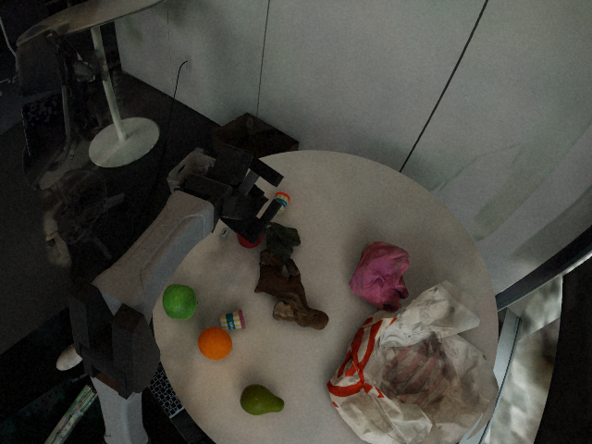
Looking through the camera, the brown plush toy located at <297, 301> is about 60.7 centimetres away.
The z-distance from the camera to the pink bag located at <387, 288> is 66.6 centimetres.
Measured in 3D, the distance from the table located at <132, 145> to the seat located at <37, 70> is 112.1 centimetres.
